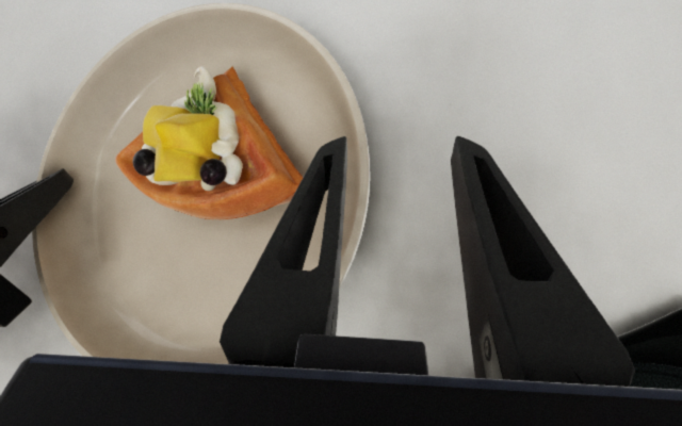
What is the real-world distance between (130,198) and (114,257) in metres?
0.04

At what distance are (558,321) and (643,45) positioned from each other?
19.0 centimetres

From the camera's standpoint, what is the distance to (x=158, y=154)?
18.9 centimetres

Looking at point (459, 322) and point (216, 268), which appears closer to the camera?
point (459, 322)

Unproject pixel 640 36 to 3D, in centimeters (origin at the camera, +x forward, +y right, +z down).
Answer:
(19.3, 14.1, -8.3)

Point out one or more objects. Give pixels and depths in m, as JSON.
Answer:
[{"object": "triangular pastry", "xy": [196, 144], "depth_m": 0.186}]

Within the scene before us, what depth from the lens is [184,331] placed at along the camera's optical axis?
0.24 m

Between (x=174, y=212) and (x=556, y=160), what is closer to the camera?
(x=556, y=160)

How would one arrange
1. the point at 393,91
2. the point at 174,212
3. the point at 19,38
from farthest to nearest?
the point at 19,38 > the point at 174,212 > the point at 393,91

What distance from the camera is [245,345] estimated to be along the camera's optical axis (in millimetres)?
64

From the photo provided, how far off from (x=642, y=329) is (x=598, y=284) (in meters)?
0.02

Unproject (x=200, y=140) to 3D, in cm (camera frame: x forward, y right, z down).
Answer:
(18.7, -6.3, -3.3)

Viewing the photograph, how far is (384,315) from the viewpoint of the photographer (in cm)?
20.9

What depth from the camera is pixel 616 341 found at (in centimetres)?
6.4

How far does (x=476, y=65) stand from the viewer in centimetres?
21.5

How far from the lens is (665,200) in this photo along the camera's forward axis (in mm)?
180

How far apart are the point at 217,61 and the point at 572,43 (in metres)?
0.20

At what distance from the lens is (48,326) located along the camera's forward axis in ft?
0.91
